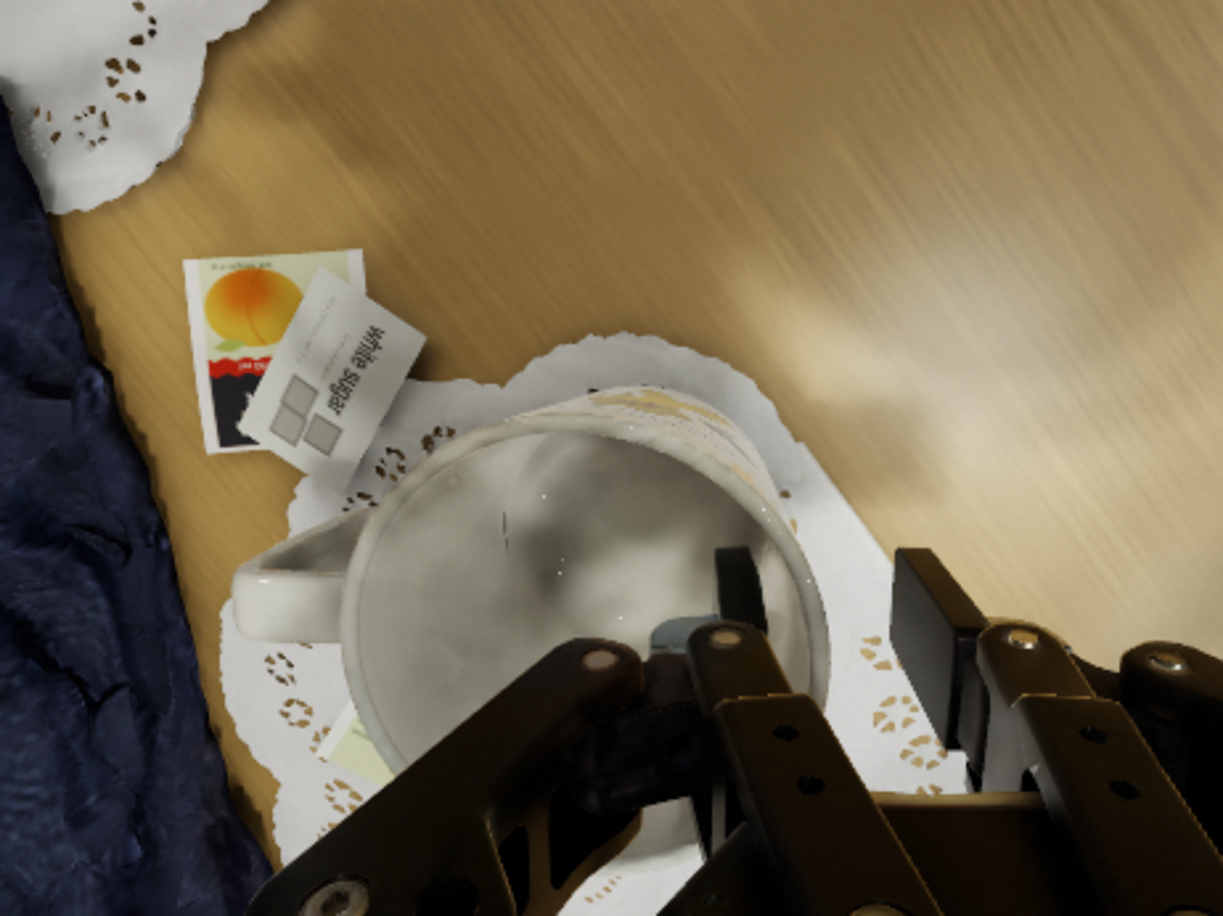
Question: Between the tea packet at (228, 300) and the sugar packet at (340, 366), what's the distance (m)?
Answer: Just about 0.040 m.

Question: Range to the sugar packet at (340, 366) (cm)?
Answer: 23.5 cm or so.

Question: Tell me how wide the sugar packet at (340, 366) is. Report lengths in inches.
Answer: About 1.5 in.

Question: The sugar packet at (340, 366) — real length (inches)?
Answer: Best guess, 2.2 in.

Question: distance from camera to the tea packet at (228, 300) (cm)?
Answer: 23.9 cm, roughly.

